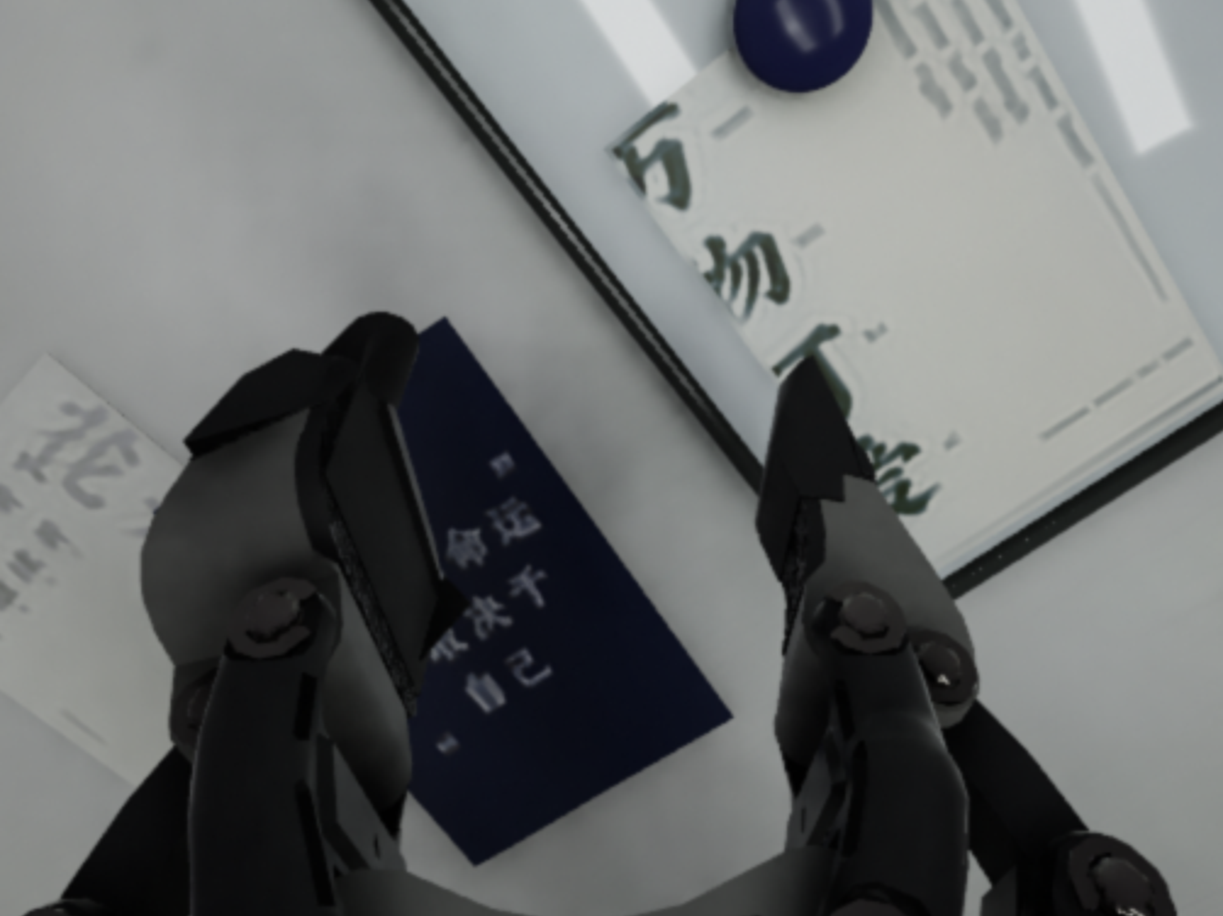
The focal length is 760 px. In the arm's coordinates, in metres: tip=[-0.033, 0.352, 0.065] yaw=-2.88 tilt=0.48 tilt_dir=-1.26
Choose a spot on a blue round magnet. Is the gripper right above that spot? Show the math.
Blue round magnet: pixel (775, 25)
Going straight down, the gripper lands at: (606, 325)
Offset right in the image: about 0.038 m
Offset up in the image: about 0.066 m
Image right, in the arm's axes = (cos(yaw), sin(yaw)) = (cos(-2.88), sin(-2.88)) = (-0.966, -0.259)
Image up, in the arm's axes = (-sin(yaw), cos(yaw)) = (0.259, -0.966)
Move = offset right * image right + offset up * image up = 0.038 * (-0.966, -0.259) + 0.066 * (0.259, -0.966) = (-0.020, -0.074) m
Target = tip + move = (-0.033, 0.352) + (-0.020, -0.074) = (-0.053, 0.278) m
Distance to move = sqrt((-0.020)^2 + (-0.074)^2) = 0.077 m
Lined up (within 0.02 m)? 0.077 >= 0.02, so no
